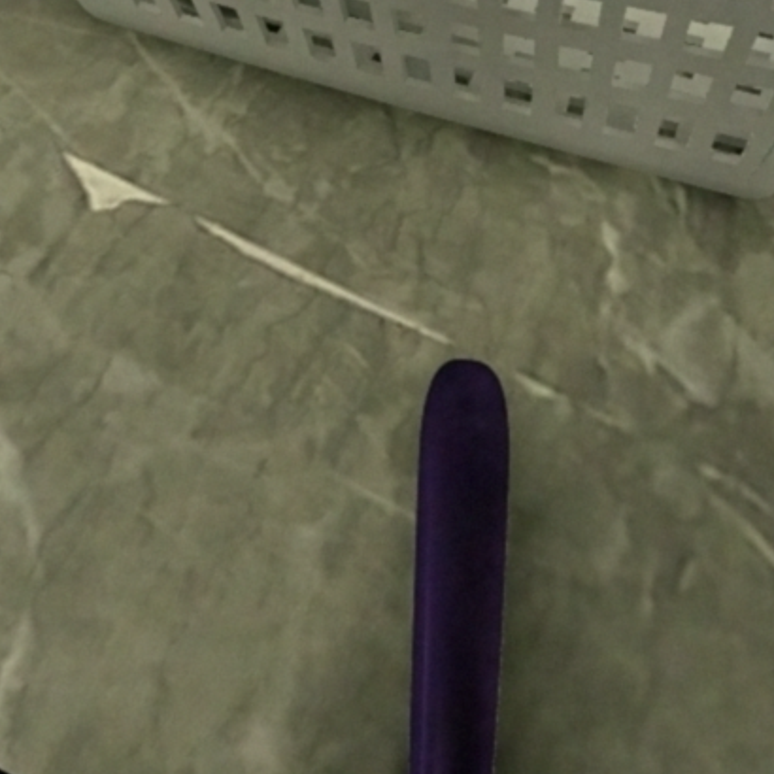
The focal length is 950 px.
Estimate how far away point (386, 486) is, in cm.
17.9
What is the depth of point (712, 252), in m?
0.210
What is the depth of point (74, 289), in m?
0.199
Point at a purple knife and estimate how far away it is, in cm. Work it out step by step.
Position in the image: (461, 729)
Edges: (411, 624), (503, 627)
Size in the image = √((503 - 411)² + (627 - 624)²) = 92 px
Physical size ≈ 1.6 cm
Depth = focal length × physical size / size in the image = 950 × 1.6 / 92 = 16.5 cm
